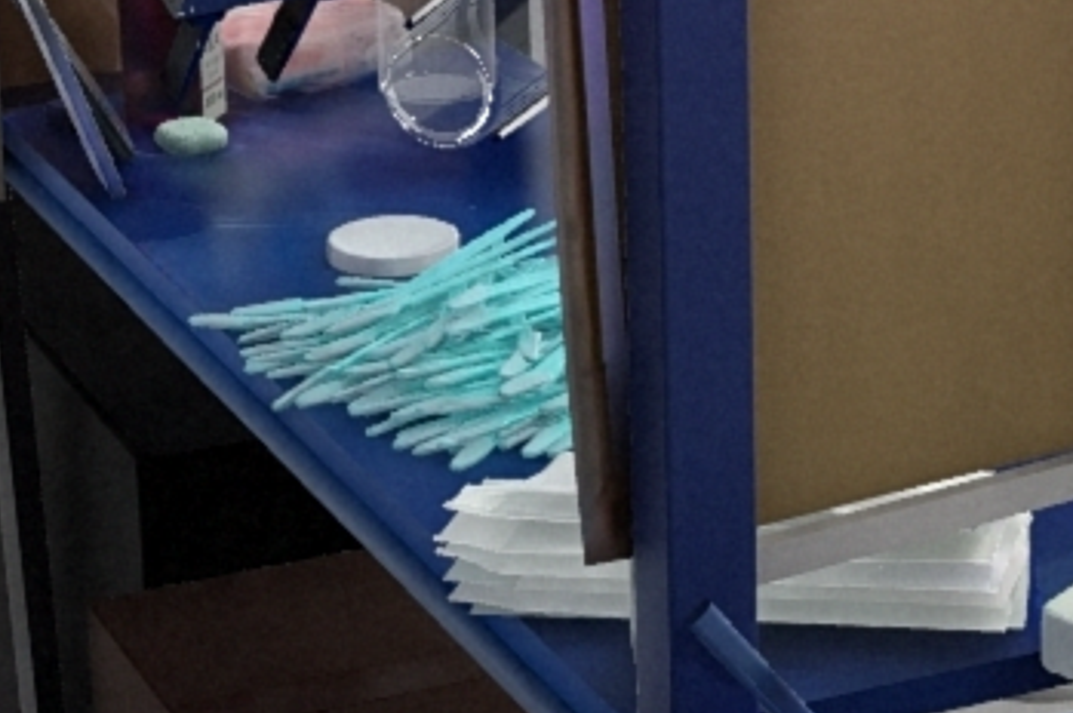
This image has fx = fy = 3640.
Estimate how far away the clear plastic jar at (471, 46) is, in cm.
228.6
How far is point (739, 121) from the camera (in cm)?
150.5
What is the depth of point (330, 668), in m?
2.376
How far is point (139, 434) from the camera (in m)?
2.571
